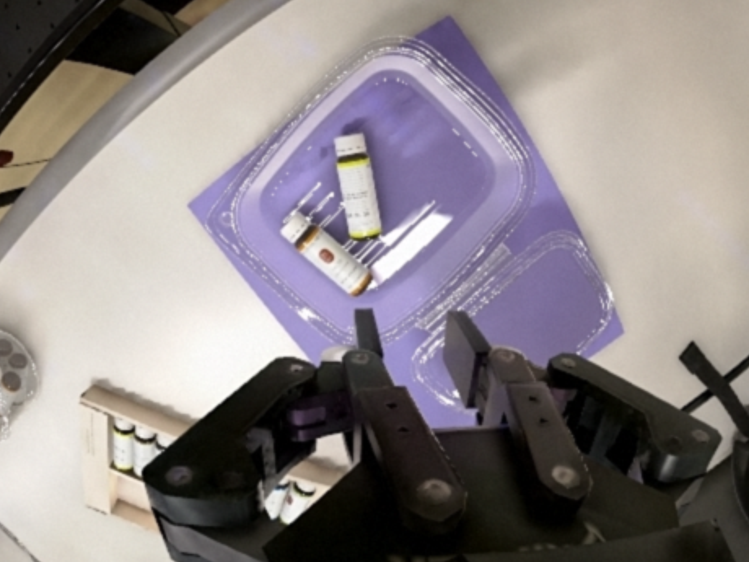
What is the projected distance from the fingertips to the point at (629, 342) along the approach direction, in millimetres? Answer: About 173 mm
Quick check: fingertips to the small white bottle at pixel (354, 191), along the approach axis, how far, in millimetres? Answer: About 160 mm
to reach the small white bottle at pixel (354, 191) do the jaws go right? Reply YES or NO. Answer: NO
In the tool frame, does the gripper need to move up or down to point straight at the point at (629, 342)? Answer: Down
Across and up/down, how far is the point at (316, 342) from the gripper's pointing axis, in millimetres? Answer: 45 mm left, then 98 mm down
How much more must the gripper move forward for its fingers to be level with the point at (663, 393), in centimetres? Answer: About 17.0 cm
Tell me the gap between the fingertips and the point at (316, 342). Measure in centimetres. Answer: About 21.8 cm
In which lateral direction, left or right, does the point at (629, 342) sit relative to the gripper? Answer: Right
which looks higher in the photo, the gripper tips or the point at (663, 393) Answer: The gripper tips
